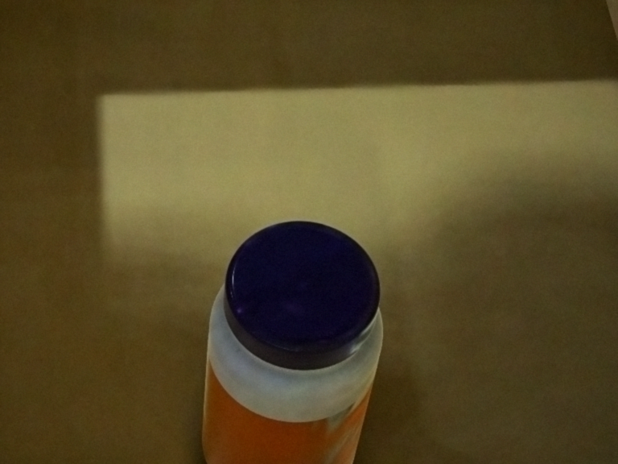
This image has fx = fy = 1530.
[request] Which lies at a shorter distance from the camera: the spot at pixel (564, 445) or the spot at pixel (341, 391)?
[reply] spot at pixel (341, 391)
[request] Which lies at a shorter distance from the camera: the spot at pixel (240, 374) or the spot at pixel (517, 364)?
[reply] spot at pixel (240, 374)
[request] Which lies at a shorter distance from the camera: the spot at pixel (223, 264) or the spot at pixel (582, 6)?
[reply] spot at pixel (223, 264)
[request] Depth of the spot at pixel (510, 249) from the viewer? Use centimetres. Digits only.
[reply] 56.1
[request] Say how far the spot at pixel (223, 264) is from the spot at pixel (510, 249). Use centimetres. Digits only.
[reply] 10.6
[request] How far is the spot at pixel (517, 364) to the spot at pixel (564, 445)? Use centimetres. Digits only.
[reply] 3.4
